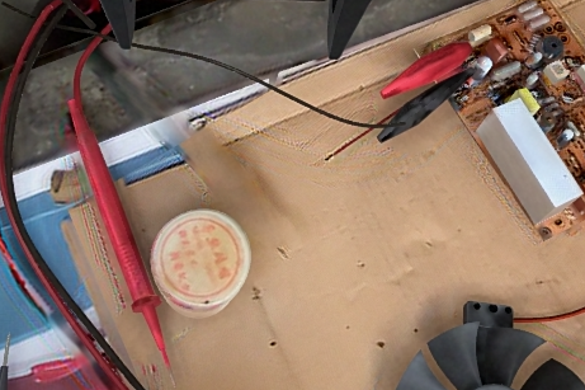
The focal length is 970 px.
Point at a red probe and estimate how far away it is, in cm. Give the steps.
Pixel: (123, 250)
Opposite edges: (81, 109), (173, 384)
Size in pixels = √((173 - 81)² + (384 - 109)²) = 290 px
Actual size ≈ 14.2 cm
Distance = focal length × actual size / size in pixels = 970 × 14.2 / 290 = 47.5 cm
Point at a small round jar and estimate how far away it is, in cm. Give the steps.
Pixel: (206, 276)
Opposite edges: (163, 297), (238, 222)
Size in pixels = √((238 - 163)² + (297 - 222)²) = 106 px
Actual size ≈ 4.6 cm
Distance = focal length × actual size / size in pixels = 970 × 4.6 / 106 = 42.1 cm
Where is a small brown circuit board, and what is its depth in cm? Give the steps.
Pixel: (519, 109)
Opposite edges: (440, 36), (574, 225)
Size in pixels = √((574 - 440)² + (225 - 36)²) = 232 px
Actual size ≈ 11.5 cm
Distance = focal length × actual size / size in pixels = 970 × 11.5 / 232 = 48.1 cm
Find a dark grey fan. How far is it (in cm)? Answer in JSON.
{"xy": [475, 346], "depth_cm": 42.6}
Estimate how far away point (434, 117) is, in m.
0.494
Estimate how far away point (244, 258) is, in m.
0.423
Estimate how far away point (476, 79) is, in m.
0.498
